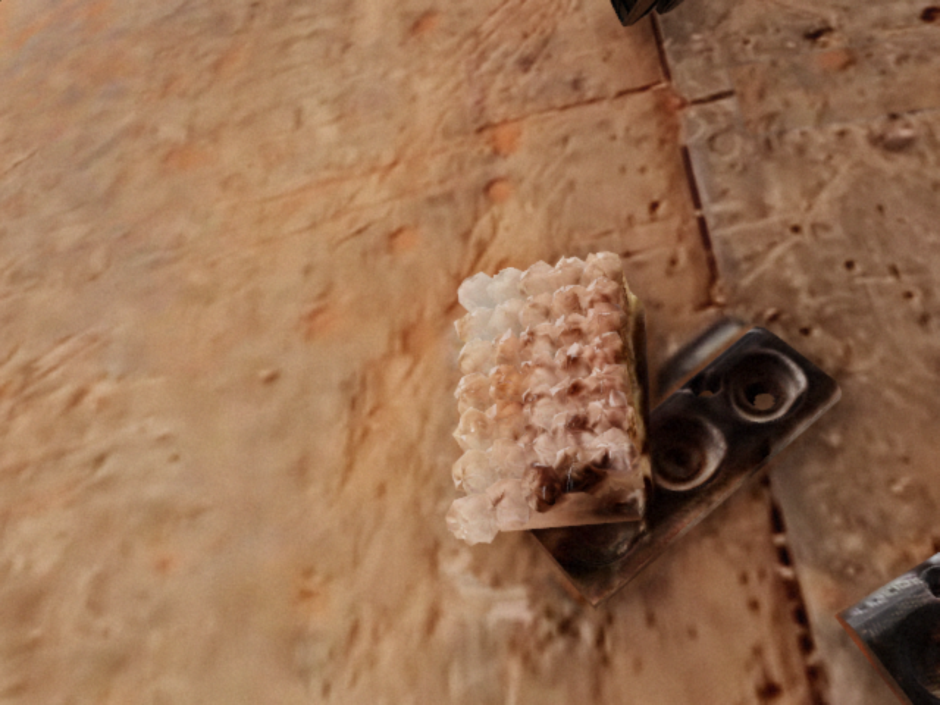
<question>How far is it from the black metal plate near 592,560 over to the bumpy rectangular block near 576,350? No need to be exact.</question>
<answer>Roughly 5cm.</answer>
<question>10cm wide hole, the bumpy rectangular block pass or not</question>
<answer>Yes.</answer>
